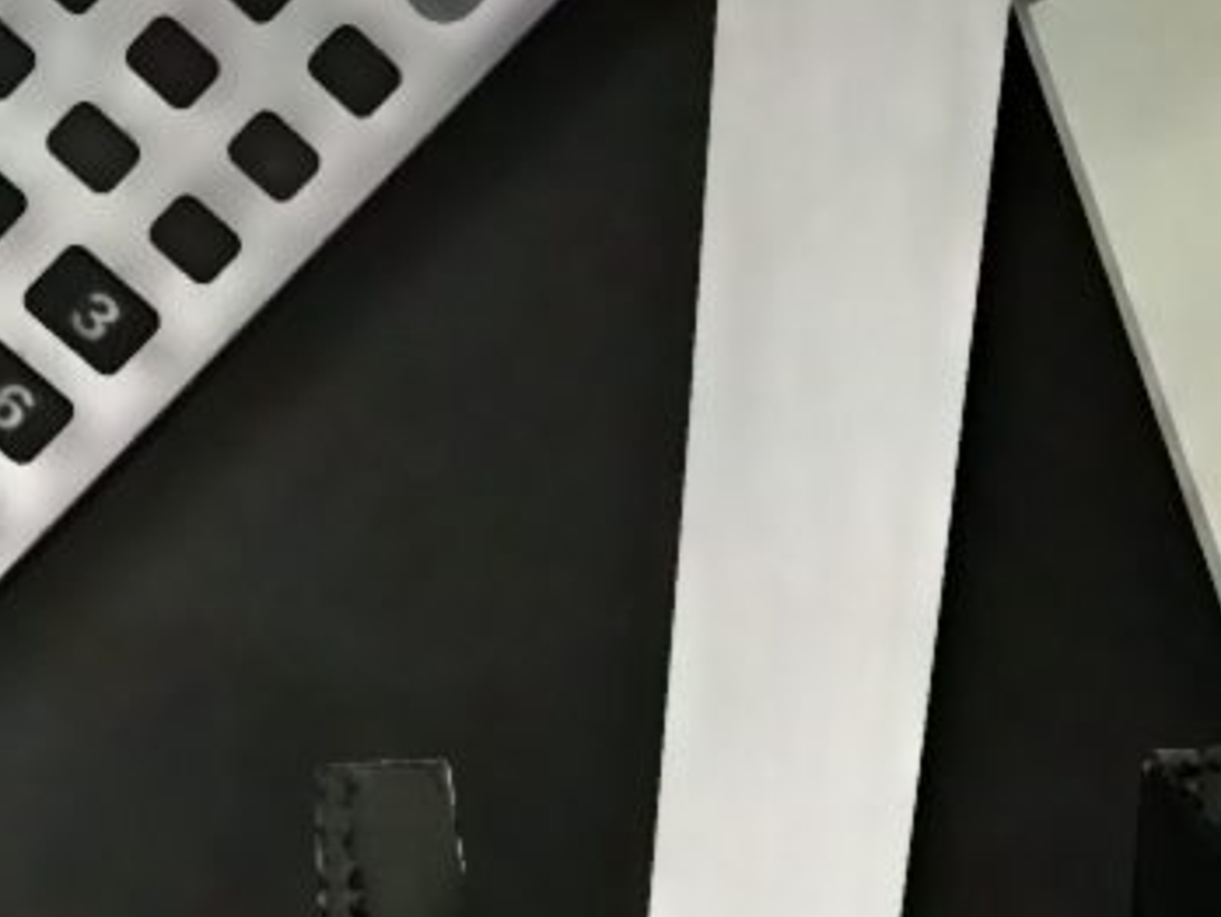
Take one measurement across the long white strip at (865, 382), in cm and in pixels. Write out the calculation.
True size ≈ 2.3 cm
Edges: (692, 362), (964, 394)
Size in pixels = √((964 - 692)² + (394 - 362)²) = 274 px
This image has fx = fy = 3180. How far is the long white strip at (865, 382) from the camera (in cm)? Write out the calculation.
Depth = focal length · true size / size in pixels = 3180 · 2.3 / 274 = 26.7 cm
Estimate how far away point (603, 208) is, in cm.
26.5
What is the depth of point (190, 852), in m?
0.288
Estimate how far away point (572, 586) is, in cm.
27.9
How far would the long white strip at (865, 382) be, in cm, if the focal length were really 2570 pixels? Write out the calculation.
Depth = focal length · true size / size in pixels = 2570 · 2.3 / 274 = 21.6 cm
